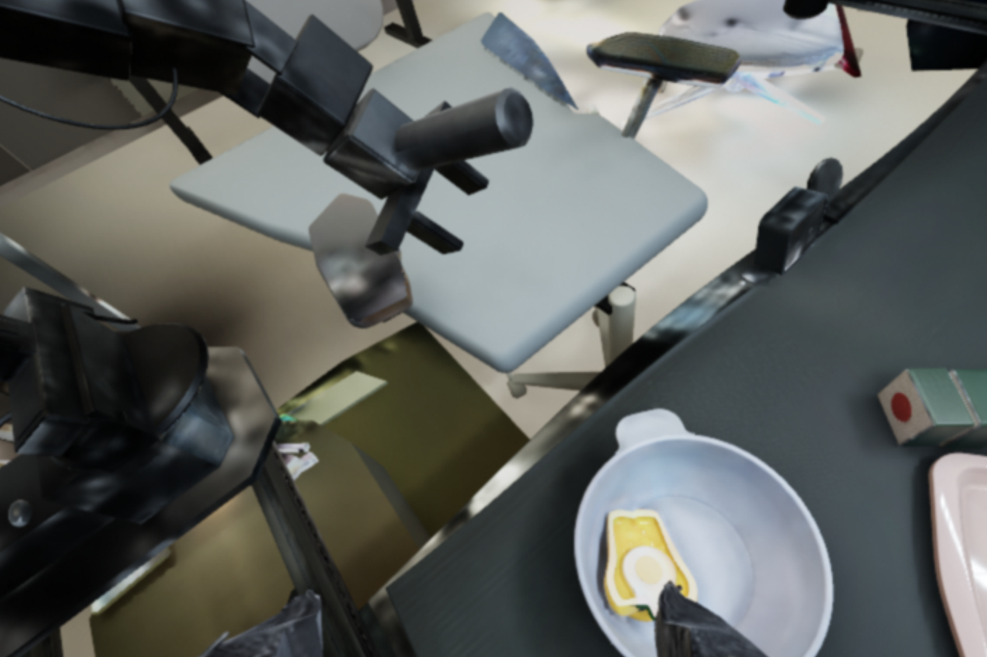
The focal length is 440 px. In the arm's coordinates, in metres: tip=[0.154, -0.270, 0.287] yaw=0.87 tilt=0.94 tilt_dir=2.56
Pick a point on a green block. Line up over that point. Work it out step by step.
Green block: at (927, 423)
Spot straight below the gripper: (568, 624)
Offset right in the picture ≈ 0.214 m
Offset up in the picture ≈ 0.097 m
Picture right, in the arm's axes = (cos(yaw), sin(yaw)) = (cos(0.87), sin(0.87)) = (0.645, 0.764)
Picture up, in the arm's axes = (-sin(yaw), cos(yaw)) = (-0.764, 0.645)
Move = offset right × picture right + offset up × picture up = 0.214 × (0.645, 0.764) + 0.097 × (-0.764, 0.645) = (0.064, 0.226) m
Target = tip + move = (0.154, -0.270) + (0.064, 0.226) = (0.218, -0.044) m
Length of the move = √(0.064² + 0.226²) = 0.235 m
Lined up before moving (within 0.02 m)? 0.235 ≥ 0.02, so no
